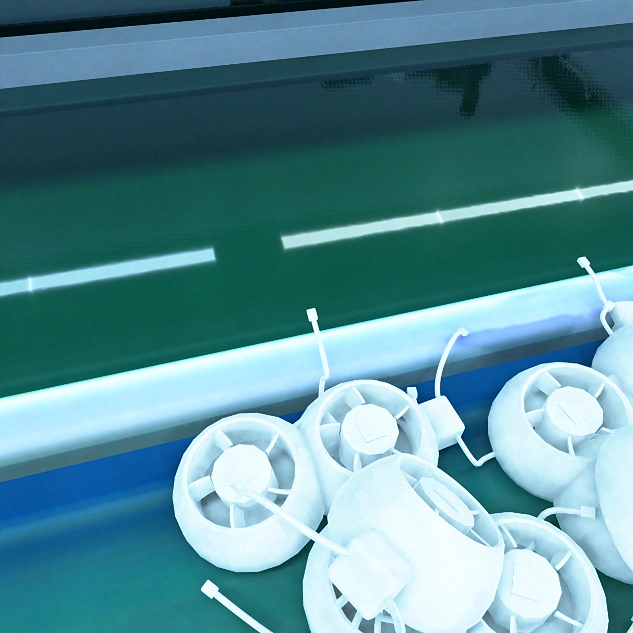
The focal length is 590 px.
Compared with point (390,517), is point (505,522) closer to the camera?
no
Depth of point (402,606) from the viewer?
approximately 19.4 centimetres
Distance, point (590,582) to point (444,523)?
approximately 6.9 centimetres
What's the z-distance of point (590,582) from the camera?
approximately 21.9 centimetres
